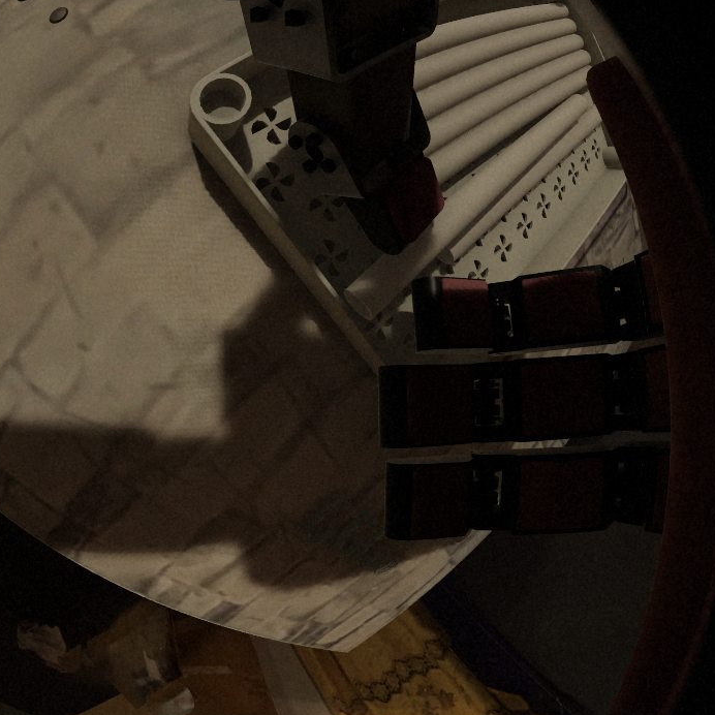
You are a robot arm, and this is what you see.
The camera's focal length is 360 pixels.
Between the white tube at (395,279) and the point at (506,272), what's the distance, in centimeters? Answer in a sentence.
Taking depth into account, the white tube at (395,279) and the point at (506,272) are 9.9 centimeters apart.
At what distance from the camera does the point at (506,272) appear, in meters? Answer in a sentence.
From the viewpoint of this photo, the point at (506,272) is 0.182 meters away.
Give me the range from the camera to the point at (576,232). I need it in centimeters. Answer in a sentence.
From the lens, the point at (576,232) is about 18.1 centimeters away.
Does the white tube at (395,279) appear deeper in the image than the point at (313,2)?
Yes.
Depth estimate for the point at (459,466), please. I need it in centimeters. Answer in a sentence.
From the lens, the point at (459,466) is about 10.8 centimeters away.
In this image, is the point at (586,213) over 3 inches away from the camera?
Yes.
